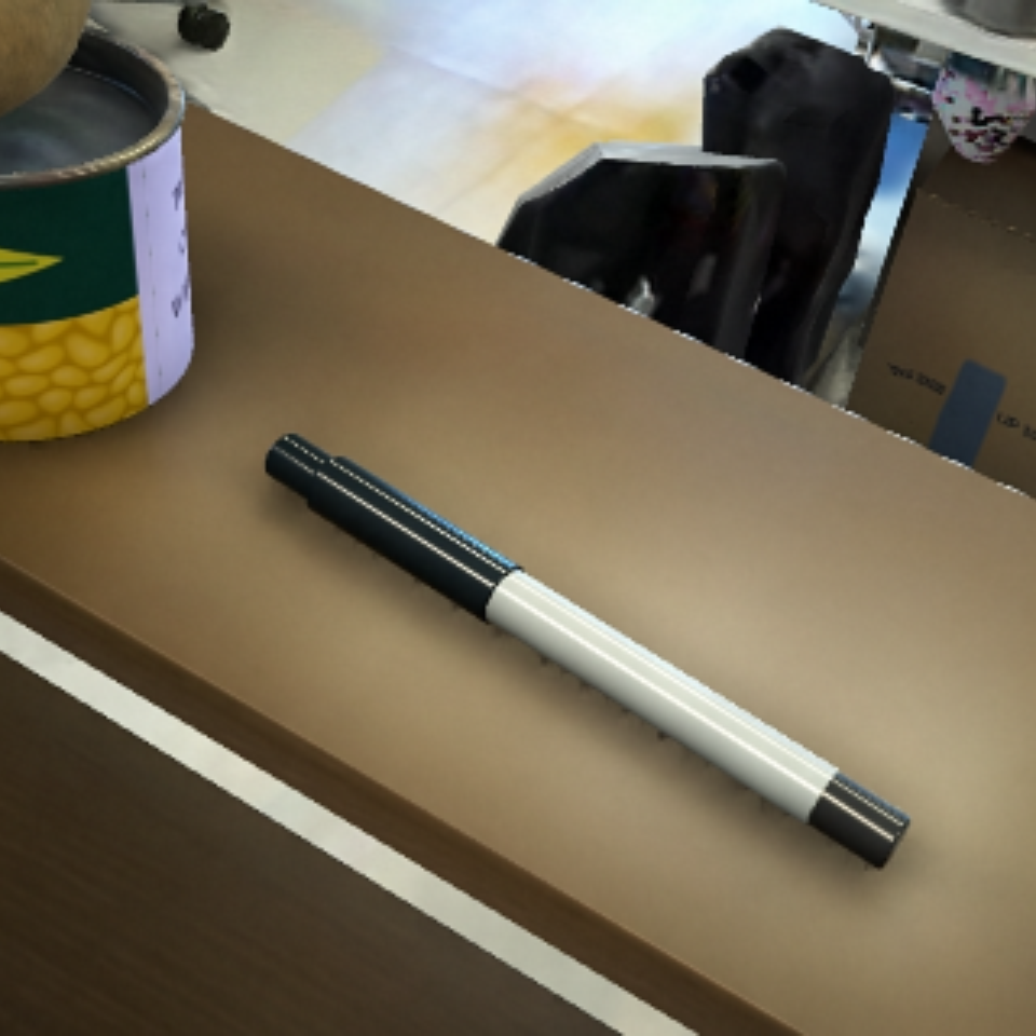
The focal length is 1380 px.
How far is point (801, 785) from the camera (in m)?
0.223
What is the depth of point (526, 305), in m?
0.328
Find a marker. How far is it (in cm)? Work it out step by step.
Location: (542, 610)
Opposite edges: (495, 589), (896, 844)
Size in the image = √((896 − 495)² + (844 − 589)²) = 475 px
Real size ≈ 8.1 cm
Depth = focal length × real size / size in the image = 1380 × 8.1 / 475 = 23.5 cm
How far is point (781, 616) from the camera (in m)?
0.266
